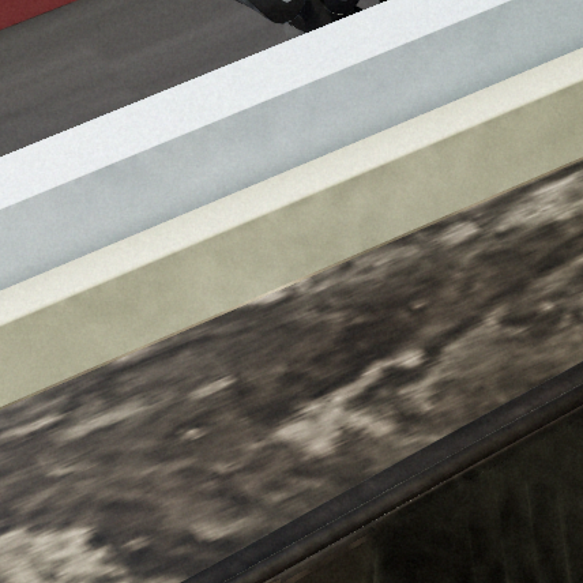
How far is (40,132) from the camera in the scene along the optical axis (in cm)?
221.5

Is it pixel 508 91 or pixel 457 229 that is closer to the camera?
pixel 457 229

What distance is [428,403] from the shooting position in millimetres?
762

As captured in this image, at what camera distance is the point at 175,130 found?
35.76 inches

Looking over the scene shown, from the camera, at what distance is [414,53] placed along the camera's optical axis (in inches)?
36.71

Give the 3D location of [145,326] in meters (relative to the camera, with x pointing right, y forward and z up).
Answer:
(-0.039, 0.923, -0.009)

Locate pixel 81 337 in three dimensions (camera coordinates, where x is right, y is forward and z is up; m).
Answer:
(-0.055, 0.914, -0.012)

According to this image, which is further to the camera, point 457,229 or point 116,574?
point 457,229

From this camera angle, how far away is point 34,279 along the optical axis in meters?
0.908

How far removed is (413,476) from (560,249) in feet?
0.569

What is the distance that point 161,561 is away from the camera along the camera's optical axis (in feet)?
2.403

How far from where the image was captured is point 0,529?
0.743 meters

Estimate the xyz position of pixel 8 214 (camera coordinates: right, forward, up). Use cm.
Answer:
(-7.3, 89.3, 2.0)

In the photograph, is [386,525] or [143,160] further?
[143,160]

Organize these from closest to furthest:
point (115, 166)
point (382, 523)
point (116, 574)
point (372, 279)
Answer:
point (382, 523)
point (116, 574)
point (372, 279)
point (115, 166)

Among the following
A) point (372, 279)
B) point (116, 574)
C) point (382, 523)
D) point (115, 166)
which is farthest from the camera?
point (115, 166)

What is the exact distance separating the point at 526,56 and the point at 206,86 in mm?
94

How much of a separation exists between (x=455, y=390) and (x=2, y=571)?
109 mm

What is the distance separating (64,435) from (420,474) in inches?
5.91

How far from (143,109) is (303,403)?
0.566 feet

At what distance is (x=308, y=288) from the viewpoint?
793 millimetres

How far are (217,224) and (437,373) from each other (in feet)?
0.536

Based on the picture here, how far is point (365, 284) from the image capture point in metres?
0.793
